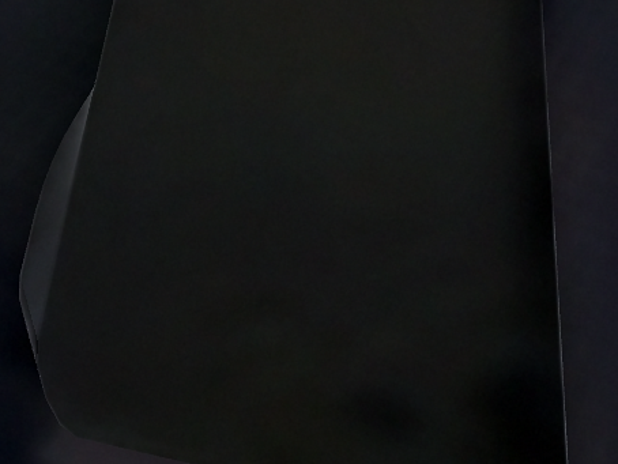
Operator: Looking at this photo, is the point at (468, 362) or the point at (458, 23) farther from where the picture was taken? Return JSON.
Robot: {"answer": "point at (458, 23)"}
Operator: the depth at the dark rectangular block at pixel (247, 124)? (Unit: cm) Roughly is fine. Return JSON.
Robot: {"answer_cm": 22}
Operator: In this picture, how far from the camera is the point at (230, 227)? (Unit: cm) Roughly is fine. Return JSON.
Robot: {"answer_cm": 21}
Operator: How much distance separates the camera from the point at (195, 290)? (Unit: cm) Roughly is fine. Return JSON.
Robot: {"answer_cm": 21}
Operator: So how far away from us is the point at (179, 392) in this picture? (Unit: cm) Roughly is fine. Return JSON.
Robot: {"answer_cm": 20}
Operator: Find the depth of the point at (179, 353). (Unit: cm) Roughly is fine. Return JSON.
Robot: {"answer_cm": 20}
